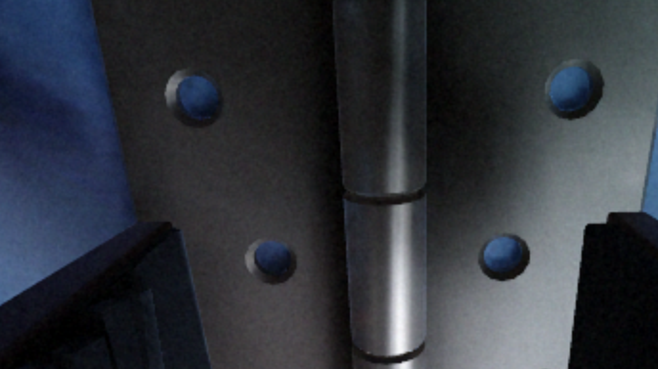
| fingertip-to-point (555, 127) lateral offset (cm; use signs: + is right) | 2.3 |
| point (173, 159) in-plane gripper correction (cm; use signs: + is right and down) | [-3.2, -1.7] |
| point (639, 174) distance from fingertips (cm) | 4.2 |
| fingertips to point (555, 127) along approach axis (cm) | 1.6 |
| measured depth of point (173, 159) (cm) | 7.6 |
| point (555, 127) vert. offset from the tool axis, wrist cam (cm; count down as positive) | -2.1 |
